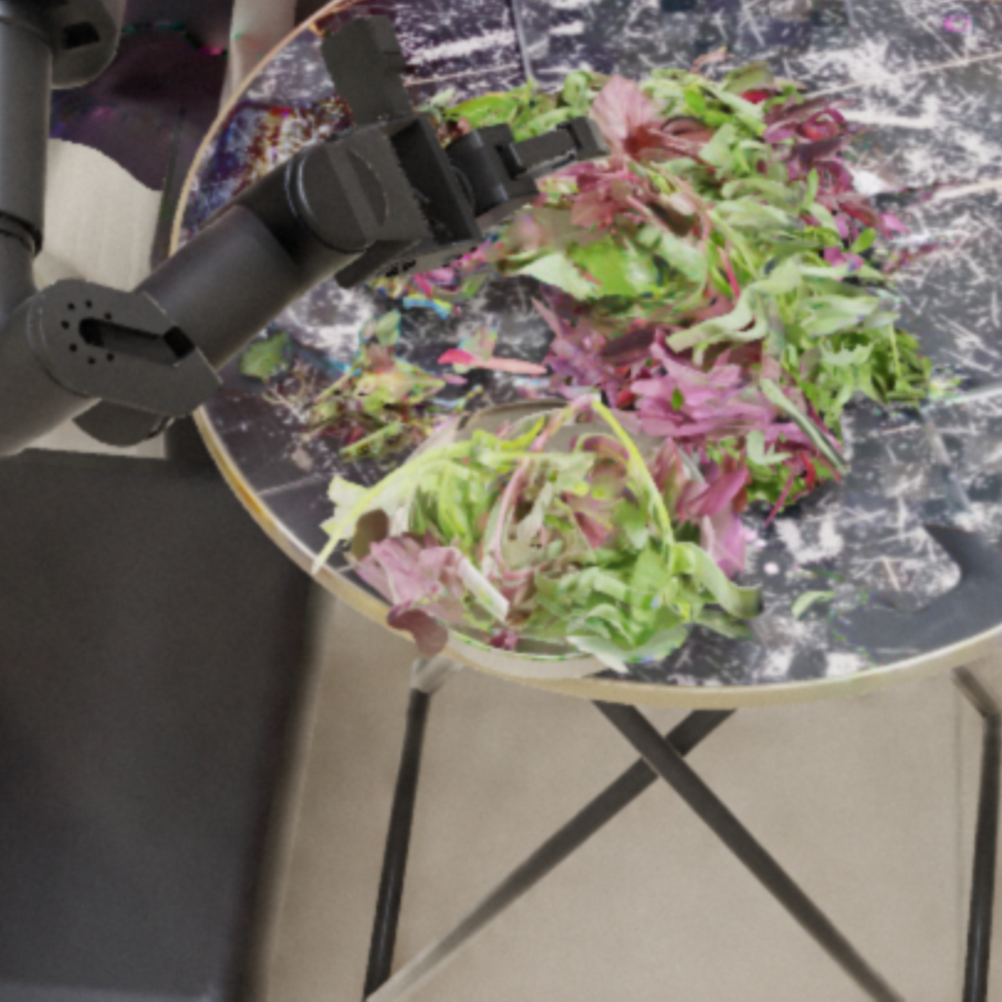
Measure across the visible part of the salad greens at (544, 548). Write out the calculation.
True size ≈ 25.2 cm
Endpoints: (378, 591), (729, 501)
Apparent size = √((729 - 378)² + (591 - 501)²) = 362 px
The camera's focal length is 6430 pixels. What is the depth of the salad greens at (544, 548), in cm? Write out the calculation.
Depth = focal length · true size / apparent size = 6430 · 25.2 / 362 = 447.6 cm
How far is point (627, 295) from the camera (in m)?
4.62
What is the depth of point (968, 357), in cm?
464.9
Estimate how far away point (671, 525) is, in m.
4.47
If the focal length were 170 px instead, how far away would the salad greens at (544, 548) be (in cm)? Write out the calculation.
Depth = focal length · true size / apparent size = 170 · 25.2 / 362 = 11.8 cm
